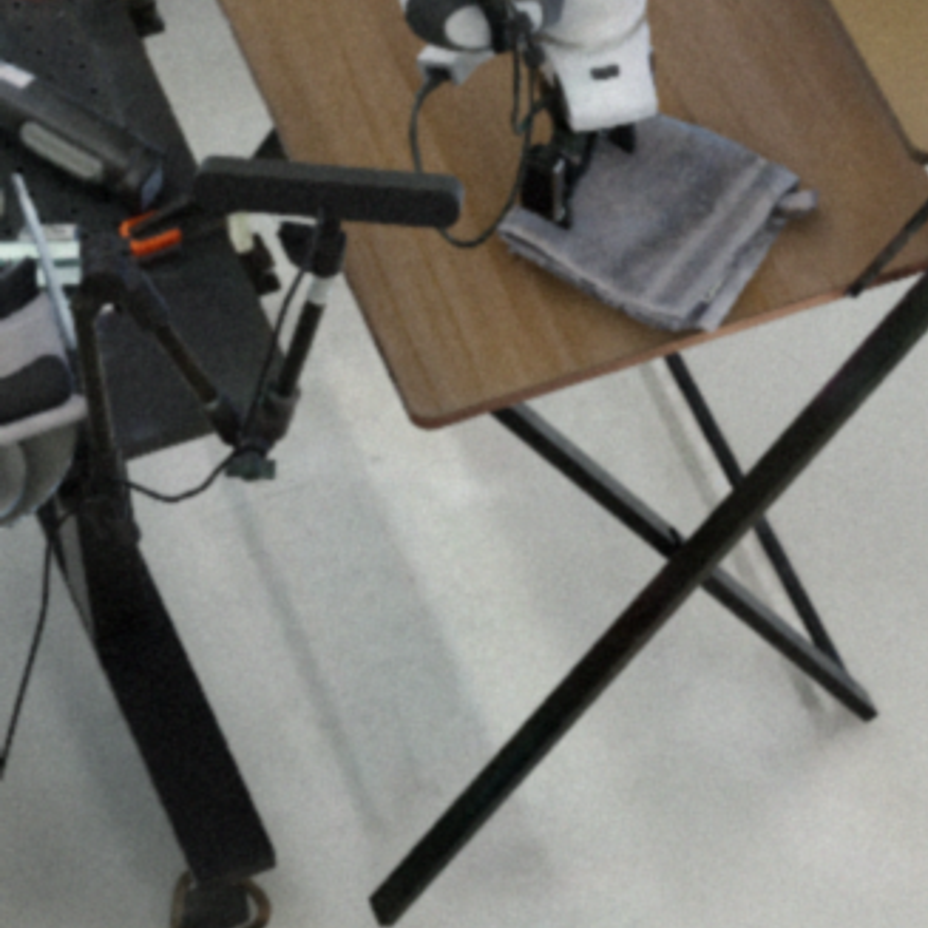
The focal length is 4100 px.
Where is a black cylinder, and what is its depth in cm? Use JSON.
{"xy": [66, 137], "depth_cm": 299.8}
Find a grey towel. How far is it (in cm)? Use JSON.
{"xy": [676, 191], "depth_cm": 312.1}
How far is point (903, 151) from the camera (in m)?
3.181
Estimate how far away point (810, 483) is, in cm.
385.0
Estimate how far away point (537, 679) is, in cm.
371.6
